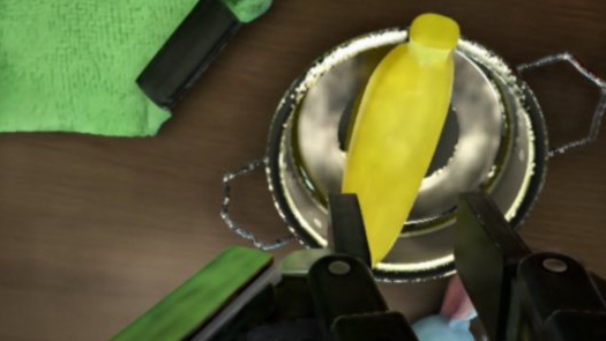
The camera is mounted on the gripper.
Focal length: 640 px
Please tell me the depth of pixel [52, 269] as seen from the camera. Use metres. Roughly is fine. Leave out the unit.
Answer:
0.30
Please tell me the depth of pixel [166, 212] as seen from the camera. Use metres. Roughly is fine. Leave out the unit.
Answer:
0.28
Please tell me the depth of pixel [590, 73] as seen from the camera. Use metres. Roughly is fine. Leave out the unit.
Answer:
0.22
